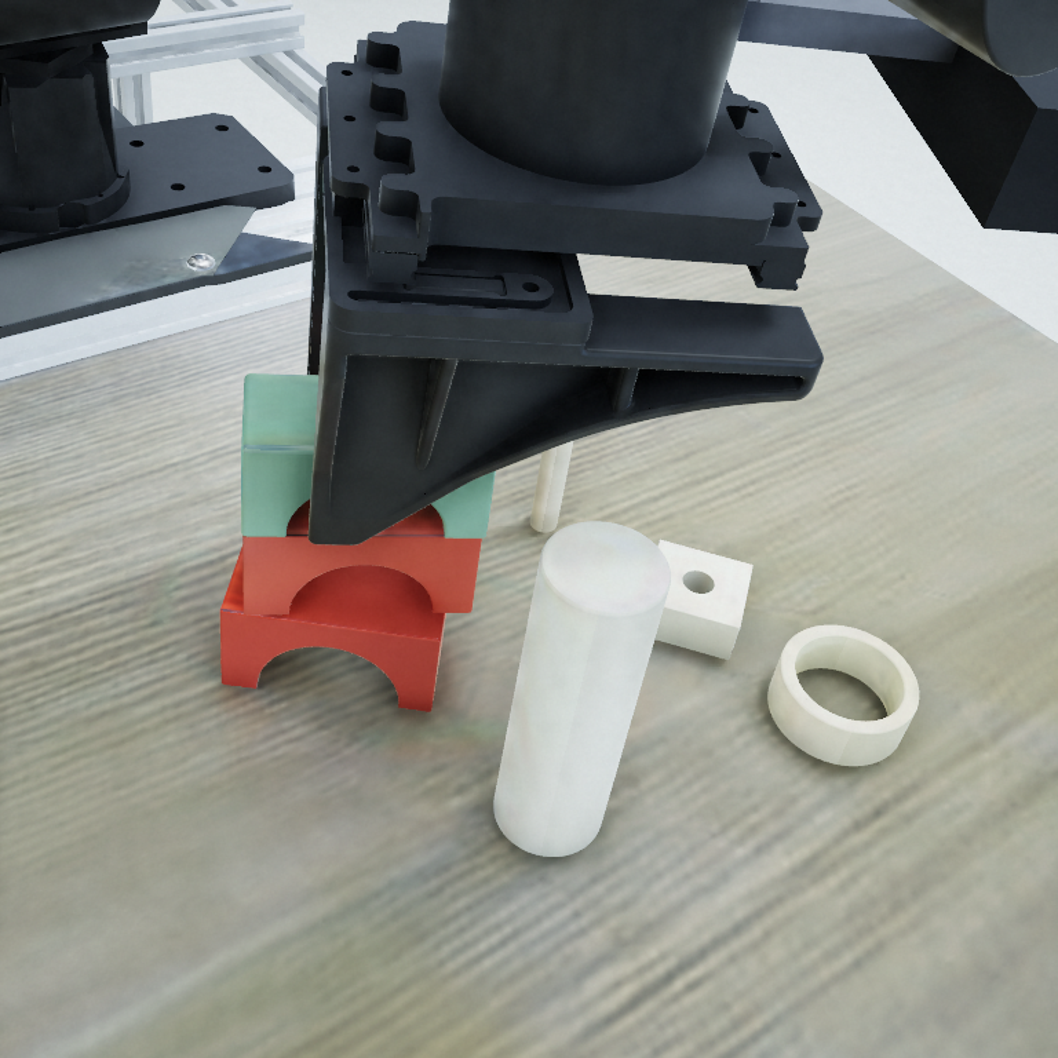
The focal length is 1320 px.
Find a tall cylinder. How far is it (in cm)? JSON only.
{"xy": [573, 712], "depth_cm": 29.8}
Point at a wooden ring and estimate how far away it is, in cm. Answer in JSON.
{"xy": [812, 719], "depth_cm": 36.6}
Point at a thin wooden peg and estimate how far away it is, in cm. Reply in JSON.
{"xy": [540, 520], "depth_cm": 42.3}
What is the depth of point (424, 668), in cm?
35.5
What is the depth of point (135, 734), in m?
0.349
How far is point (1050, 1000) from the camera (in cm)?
32.6
